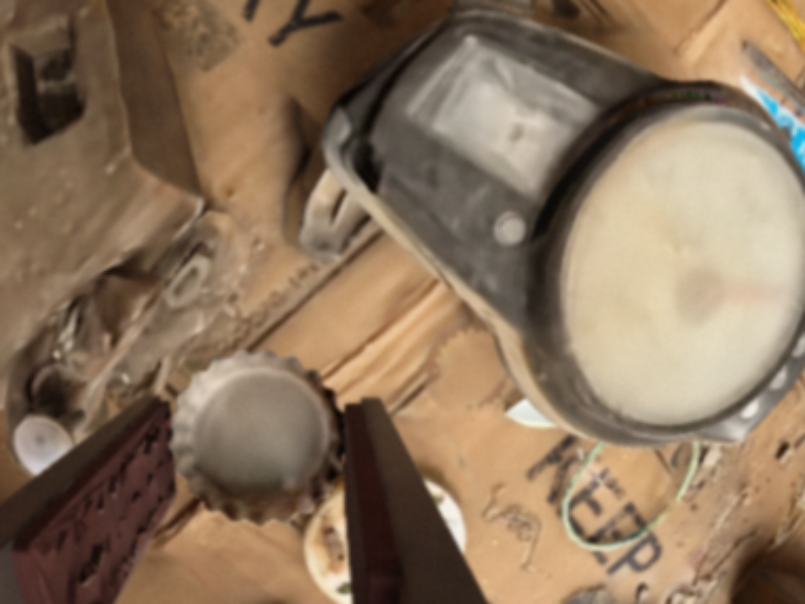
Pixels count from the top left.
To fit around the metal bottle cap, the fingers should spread 3.1 centimetres.
